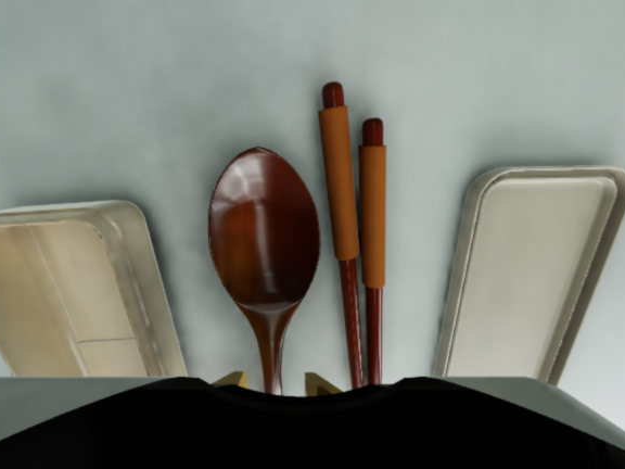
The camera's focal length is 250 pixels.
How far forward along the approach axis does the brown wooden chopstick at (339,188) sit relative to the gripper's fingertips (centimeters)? 2.0 cm.
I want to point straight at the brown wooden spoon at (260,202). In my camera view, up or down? Up.
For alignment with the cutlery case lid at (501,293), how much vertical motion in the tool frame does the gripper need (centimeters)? Up: 3.0 cm.
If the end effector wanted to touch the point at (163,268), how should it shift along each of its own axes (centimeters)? Left: 4.7 cm, up: 4.0 cm and forward: 2.3 cm.
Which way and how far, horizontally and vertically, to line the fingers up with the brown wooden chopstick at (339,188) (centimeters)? Right: 2.4 cm and up: 7.5 cm.
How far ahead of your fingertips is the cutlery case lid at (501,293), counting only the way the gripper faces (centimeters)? 1.8 cm.
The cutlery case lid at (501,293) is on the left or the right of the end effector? Right.
